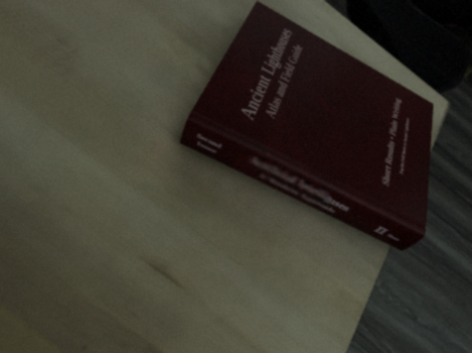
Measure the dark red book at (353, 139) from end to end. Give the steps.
Physical size ~ 24.0 cm
Opposite edges: (215, 70), (429, 177)
Size in pixels = sqrt((429 - 215)**2 + (177 - 70)**2) = 239 px
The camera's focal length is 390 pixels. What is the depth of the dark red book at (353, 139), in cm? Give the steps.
Depth = focal length * physical size / size in pixels = 390 * 24.0 / 239 = 39.2 cm
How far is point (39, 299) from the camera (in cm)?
25.0
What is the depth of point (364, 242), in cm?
38.4
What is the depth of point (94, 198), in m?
0.294
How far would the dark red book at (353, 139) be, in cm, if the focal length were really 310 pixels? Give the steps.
Depth = focal length * physical size / size in pixels = 310 * 24.0 / 239 = 31.1 cm
